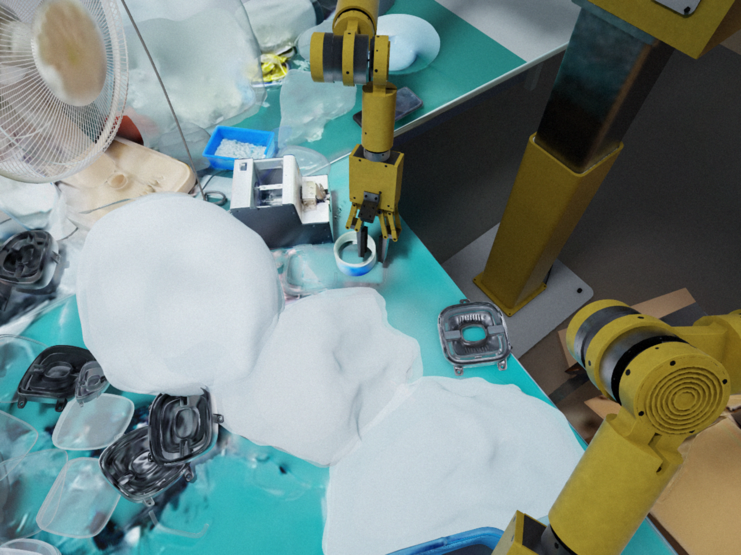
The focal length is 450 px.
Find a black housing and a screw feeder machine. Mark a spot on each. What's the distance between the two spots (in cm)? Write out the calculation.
Black housing: at (36, 256), depth ≈ 92.3 cm
Screw feeder machine: at (294, 219), depth ≈ 87.6 cm
Offset in the image plane ≈ 53.8 cm
Depth offset = 92.3 - 87.6 = 4.7 cm
Total distance = sqrt(offset in the image plane^2 + depth offset^2) = sqrt(53.8^2 + 4.7^2) = 54.0 cm
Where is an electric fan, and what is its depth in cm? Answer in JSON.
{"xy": [41, 43], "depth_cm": 65.7}
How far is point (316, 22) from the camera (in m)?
1.245
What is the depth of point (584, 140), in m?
0.942
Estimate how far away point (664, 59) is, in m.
0.829
